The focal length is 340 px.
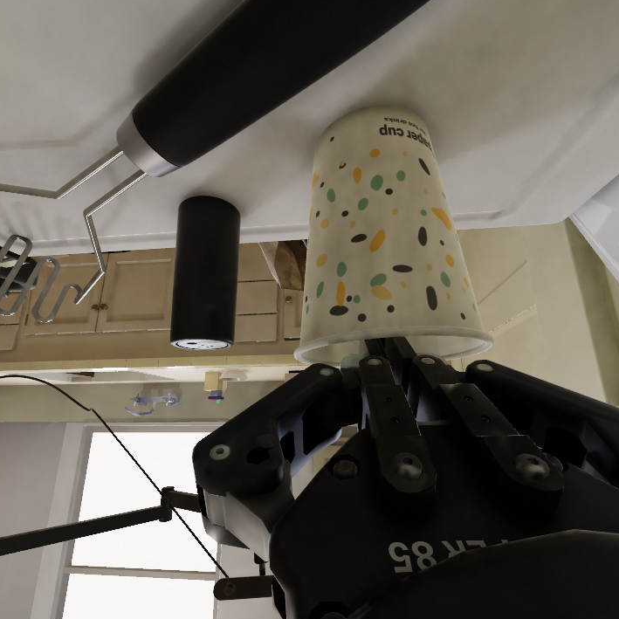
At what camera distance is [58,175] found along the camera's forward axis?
0.196 metres

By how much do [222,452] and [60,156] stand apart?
18.9cm

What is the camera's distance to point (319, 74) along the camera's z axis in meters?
0.118

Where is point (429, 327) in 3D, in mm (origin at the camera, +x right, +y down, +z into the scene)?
(40, 6, 113)

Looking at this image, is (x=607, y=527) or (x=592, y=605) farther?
(x=607, y=527)

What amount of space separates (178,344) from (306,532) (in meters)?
0.162

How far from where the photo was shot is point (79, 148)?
0.178m

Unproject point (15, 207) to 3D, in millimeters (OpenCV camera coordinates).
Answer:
(-191, -66, 225)

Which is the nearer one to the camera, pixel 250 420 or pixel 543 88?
pixel 250 420

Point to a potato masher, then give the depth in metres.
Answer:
(196,91), 0.122 metres

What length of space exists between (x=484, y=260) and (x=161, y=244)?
90.1 centimetres

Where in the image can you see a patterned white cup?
[358,201]

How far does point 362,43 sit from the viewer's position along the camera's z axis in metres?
0.110

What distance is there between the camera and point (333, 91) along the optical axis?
0.492 ft

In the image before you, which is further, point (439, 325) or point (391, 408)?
point (439, 325)

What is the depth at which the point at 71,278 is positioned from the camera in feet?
5.522

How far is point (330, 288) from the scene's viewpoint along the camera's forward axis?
0.439ft

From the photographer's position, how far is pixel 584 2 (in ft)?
0.392

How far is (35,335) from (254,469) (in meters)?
2.006
